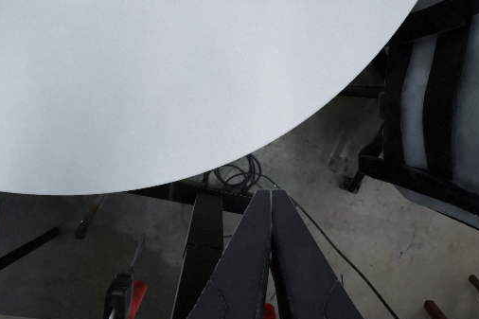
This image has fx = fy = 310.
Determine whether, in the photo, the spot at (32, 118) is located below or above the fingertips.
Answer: Above.
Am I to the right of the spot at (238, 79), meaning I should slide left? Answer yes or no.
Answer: Yes.
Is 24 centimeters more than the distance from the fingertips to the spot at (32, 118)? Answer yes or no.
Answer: No.
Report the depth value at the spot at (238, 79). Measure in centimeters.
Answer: 34.3 centimeters.
